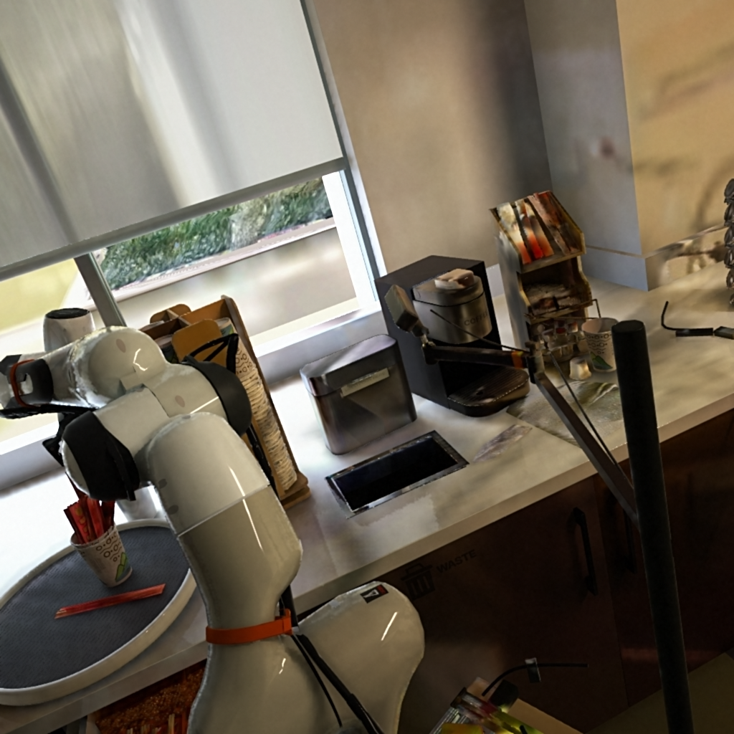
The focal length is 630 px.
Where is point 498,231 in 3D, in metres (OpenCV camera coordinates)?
(0.343, -0.352, 1.637)

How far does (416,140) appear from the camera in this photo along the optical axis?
2.016m

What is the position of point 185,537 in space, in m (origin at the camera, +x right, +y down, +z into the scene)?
(-0.178, 0.167, 0.616)

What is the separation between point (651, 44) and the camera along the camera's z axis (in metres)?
1.723

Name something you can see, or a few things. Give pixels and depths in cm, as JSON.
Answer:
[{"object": "pack", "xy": [140, 593], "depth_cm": 121.1}, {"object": "coffee cup", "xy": [105, 550], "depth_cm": 122.5}, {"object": "metal canister", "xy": [345, 396], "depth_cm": 148.8}]

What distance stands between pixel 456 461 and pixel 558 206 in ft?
2.394

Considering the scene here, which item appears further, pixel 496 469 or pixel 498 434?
pixel 498 434

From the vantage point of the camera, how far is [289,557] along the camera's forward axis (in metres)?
0.625

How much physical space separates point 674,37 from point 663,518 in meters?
1.653

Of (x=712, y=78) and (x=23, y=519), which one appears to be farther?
(x=712, y=78)

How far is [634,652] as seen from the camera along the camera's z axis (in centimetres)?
149.3

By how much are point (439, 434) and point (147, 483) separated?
0.916 metres

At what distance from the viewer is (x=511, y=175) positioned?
2.159m

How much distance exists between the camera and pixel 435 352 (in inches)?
45.38

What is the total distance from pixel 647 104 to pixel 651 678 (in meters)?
1.527

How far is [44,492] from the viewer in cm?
179.9

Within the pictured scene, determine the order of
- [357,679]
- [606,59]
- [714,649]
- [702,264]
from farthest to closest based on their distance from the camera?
1. [702,264]
2. [606,59]
3. [714,649]
4. [357,679]

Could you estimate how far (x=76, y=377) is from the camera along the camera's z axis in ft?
2.534
